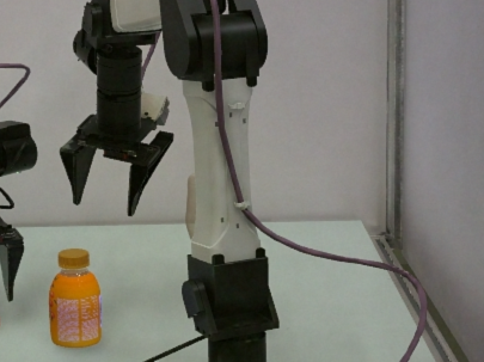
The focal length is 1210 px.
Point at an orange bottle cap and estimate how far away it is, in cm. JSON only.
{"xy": [73, 255], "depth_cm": 150.3}
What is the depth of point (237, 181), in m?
1.27
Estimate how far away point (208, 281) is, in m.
1.28
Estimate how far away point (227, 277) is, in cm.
127.6
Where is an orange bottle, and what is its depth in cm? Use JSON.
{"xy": [74, 325], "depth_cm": 149.9}
